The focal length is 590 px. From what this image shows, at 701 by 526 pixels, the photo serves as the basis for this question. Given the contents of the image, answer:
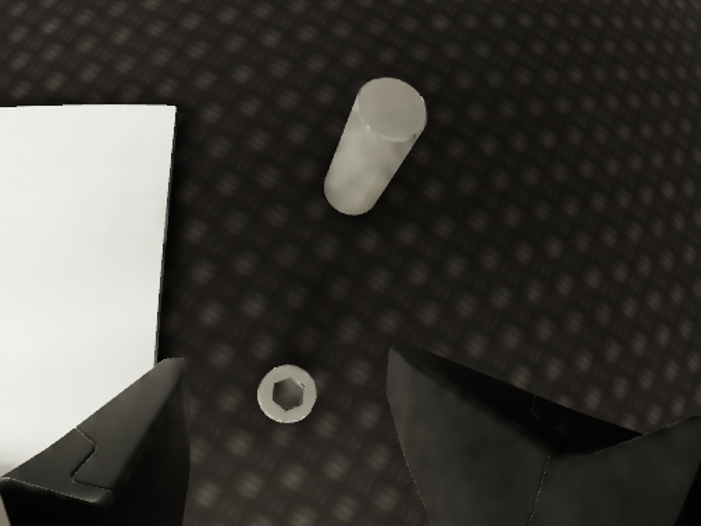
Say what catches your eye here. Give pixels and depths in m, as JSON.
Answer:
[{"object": "grey peg", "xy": [377, 153], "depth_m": 0.132}]

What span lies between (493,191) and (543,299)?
0.036 metres

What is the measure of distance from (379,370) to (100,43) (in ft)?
0.439

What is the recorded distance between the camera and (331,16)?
189 millimetres

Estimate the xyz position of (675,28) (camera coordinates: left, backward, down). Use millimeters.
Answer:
(-147, -226, -104)

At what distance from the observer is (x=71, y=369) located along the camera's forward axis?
140 millimetres

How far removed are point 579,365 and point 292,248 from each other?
0.095m

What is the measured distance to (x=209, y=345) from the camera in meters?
0.155

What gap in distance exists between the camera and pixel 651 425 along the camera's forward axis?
0.576 ft

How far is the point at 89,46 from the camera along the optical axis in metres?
0.171

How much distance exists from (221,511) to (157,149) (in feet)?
0.332

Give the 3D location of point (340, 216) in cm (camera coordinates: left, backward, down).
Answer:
(0.3, -17.1, -1.3)

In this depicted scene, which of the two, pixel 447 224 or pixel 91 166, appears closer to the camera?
pixel 91 166

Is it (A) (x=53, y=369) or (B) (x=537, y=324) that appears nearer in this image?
(A) (x=53, y=369)

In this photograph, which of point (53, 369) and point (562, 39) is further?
point (562, 39)

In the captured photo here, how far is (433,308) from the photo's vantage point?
170 mm

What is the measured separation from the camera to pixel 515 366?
0.559 ft

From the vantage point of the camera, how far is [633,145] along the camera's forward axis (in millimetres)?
201
